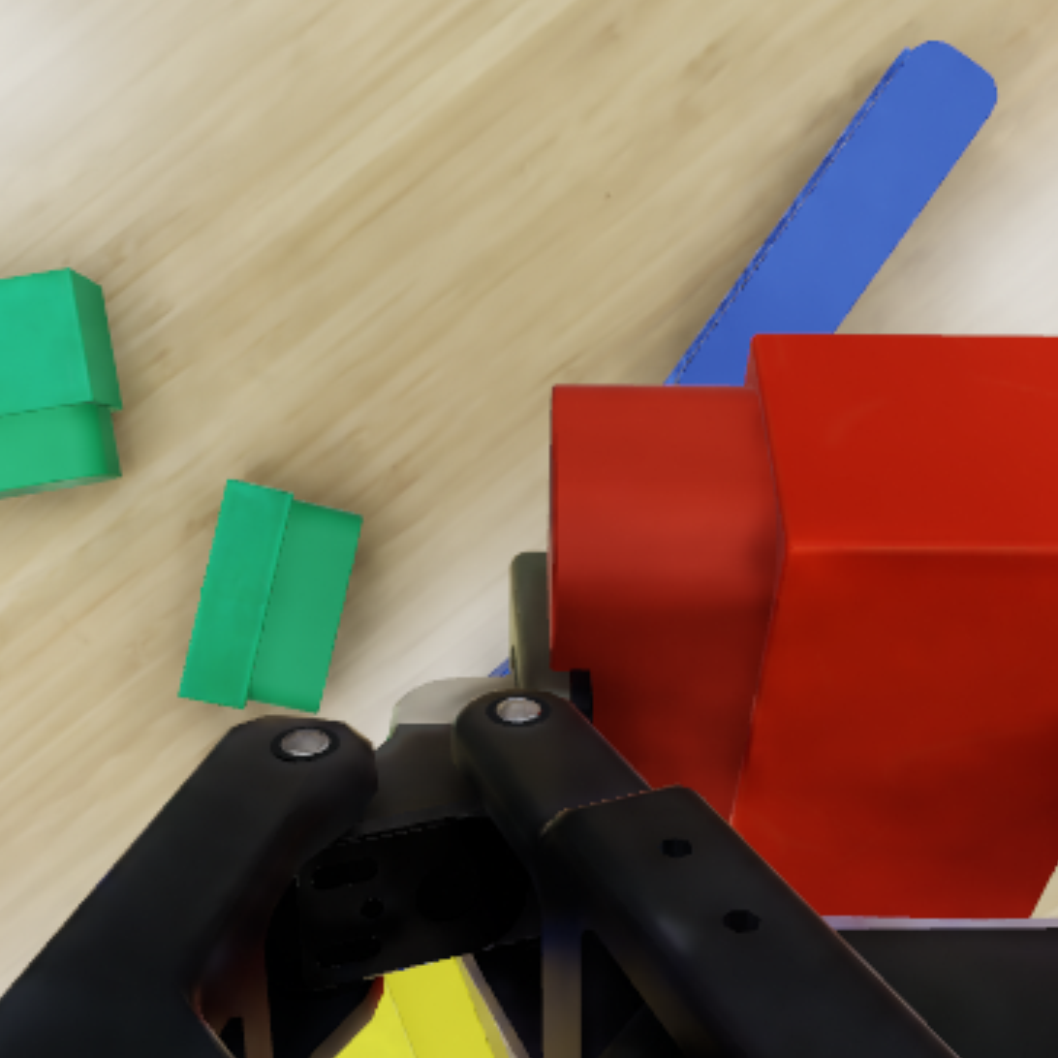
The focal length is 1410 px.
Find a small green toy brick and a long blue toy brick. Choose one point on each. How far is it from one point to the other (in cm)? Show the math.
Small green toy brick: at (263, 626), depth ≈ 39.7 cm
Long blue toy brick: at (887, 193), depth ≈ 38.6 cm
Gap in the image plane ≈ 21.1 cm
Depth gap = 39.7 - 38.6 = 1.1 cm
Straight-line distance = sqrt(gap in the image plane^2 + depth gap^2) = sqrt(21.1^2 + 1.1^2) = 21.1 cm
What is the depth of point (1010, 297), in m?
0.43
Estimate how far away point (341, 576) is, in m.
0.40
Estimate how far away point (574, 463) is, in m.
0.13
